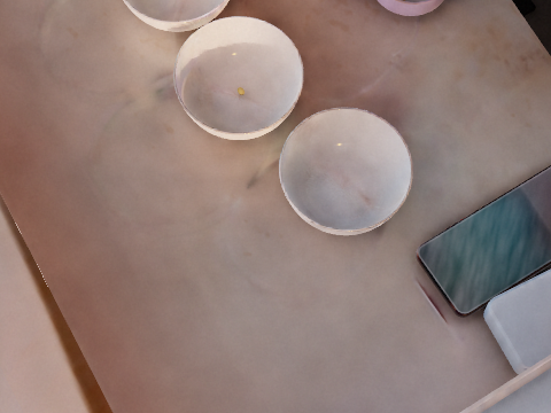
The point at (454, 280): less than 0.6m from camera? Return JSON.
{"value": false}
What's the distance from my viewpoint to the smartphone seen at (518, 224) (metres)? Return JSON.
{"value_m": 1.24}
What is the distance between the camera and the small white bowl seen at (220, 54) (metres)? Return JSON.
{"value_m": 1.29}
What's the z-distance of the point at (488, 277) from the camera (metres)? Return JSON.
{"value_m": 1.22}
